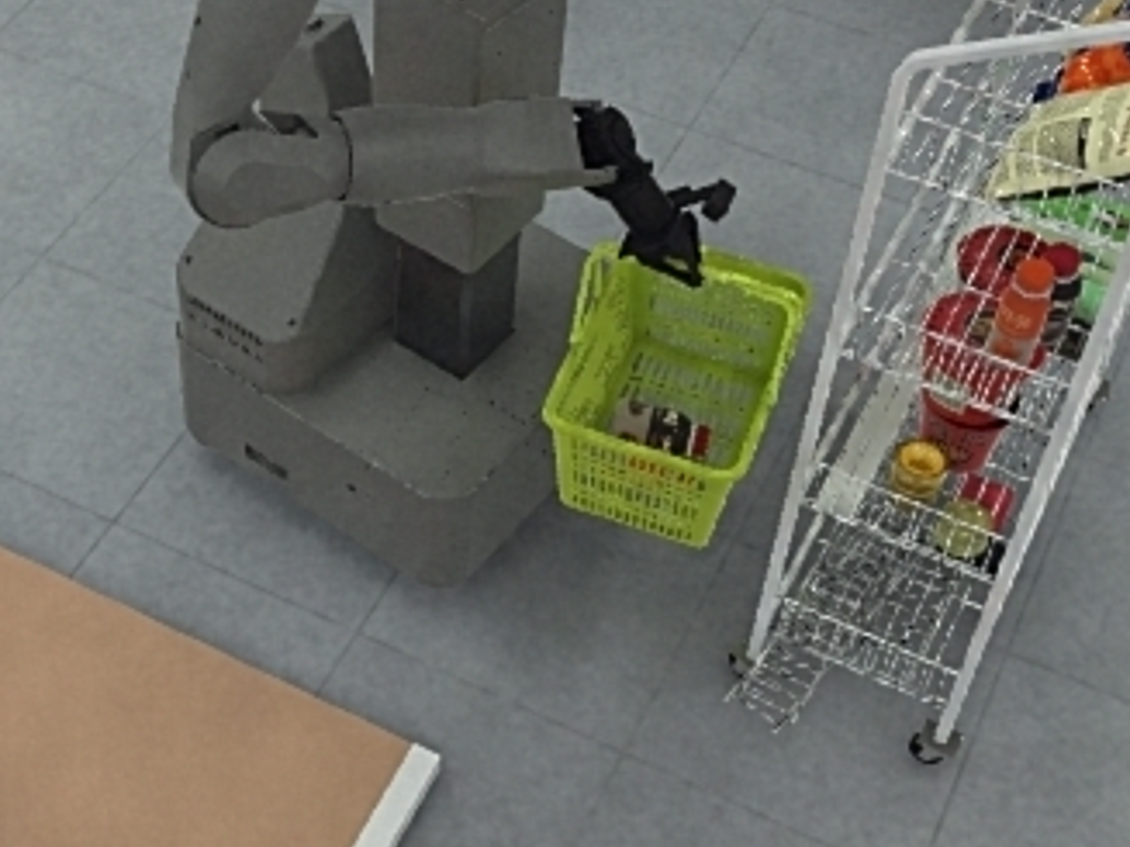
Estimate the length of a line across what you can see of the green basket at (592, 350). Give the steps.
True span ≈ 36.4 cm
Edge pixels: (621, 521), (708, 249)
Apparent span = √((708 − 621)² + (521 − 249)²) = 286 px
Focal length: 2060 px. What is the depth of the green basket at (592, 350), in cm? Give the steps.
Distance = focal length × true span / apparent span = 2060 × 36.4 / 286 = 262.2 cm
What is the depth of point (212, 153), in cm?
206.9
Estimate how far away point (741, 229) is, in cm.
332.3
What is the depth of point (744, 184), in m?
3.40
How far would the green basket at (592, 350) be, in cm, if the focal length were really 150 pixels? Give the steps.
Distance = focal length × true span / apparent span = 150 × 36.4 / 286 = 19.1 cm
